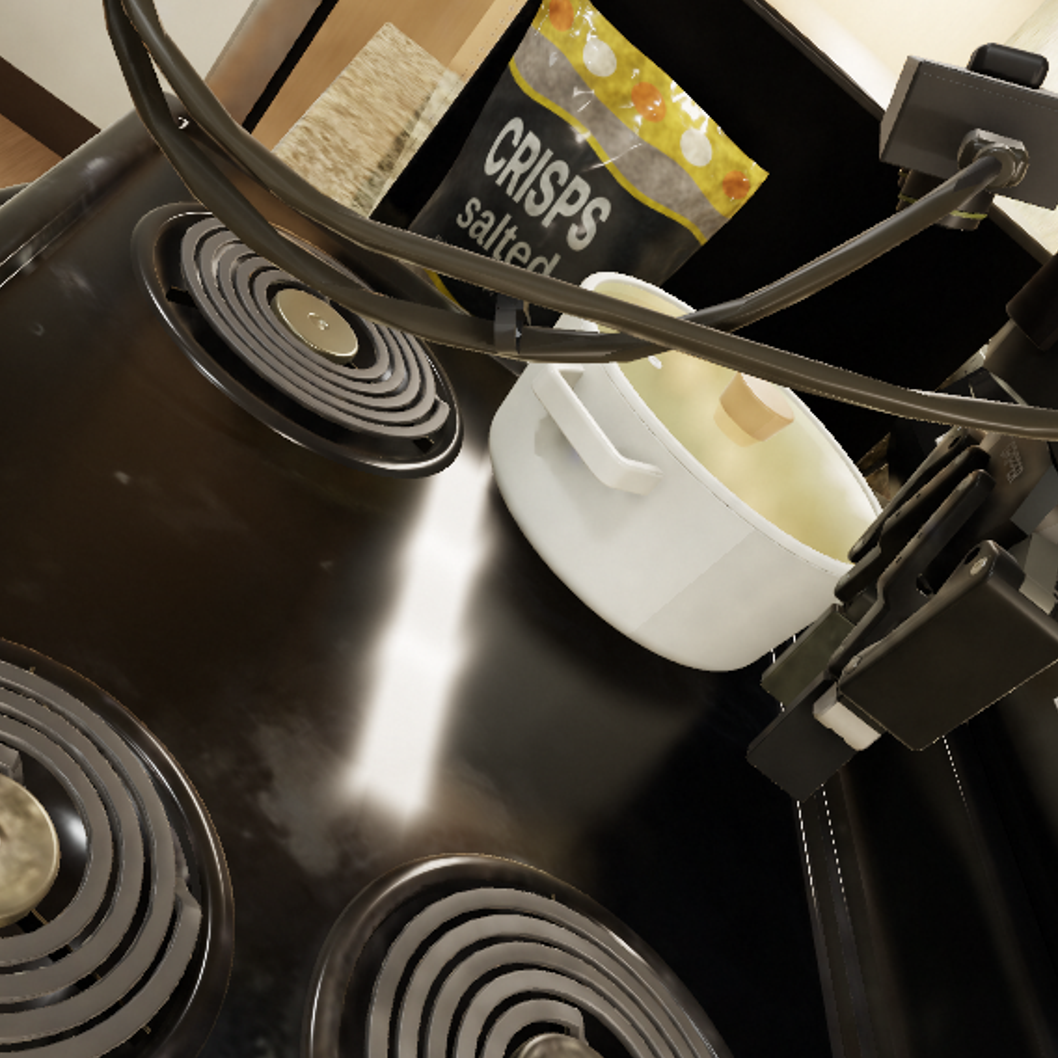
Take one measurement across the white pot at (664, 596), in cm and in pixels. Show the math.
Actual span ≈ 21.1 cm
Edge pixels: (502, 404), (776, 646)
Span in pixels = √((776 − 502)² + (646 − 404)²) = 366 px
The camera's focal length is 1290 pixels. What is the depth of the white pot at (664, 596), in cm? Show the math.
Depth = focal length × actual span / span in pixels = 1290 × 21.1 / 366 = 74.4 cm
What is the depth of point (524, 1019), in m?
0.480
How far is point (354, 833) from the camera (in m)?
0.510
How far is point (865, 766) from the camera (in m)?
0.772
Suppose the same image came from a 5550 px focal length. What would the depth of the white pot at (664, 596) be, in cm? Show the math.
Depth = focal length × actual span / span in pixels = 5550 × 21.1 / 366 = 320.0 cm
